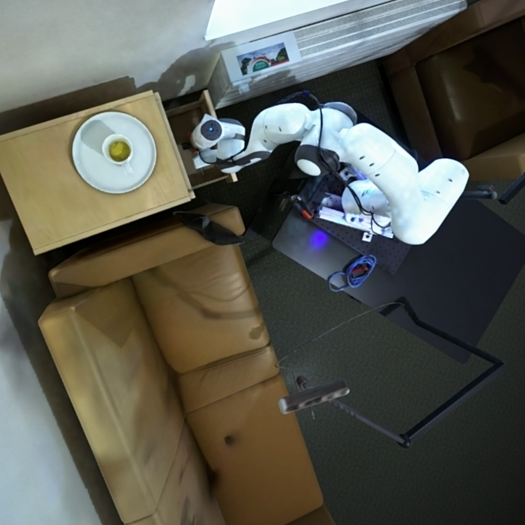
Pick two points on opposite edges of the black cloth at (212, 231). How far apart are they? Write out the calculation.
Physical size ≈ 24.1 cm
Endpoints: (179, 211), (234, 244)
Size in the image = √((234 − 179)² + (244 − 211)²) = 64 px
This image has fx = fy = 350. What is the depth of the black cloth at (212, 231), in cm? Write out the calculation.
Depth = focal length × physical size ÷ size in the image = 350 × 24.1 ÷ 64 = 131.8 cm
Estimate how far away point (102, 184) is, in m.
1.183
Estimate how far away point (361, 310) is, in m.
2.235
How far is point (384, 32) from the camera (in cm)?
145.4
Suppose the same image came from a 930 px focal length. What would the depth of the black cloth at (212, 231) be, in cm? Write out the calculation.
Depth = focal length × physical size ÷ size in the image = 930 × 24.1 ÷ 64 = 350.2 cm
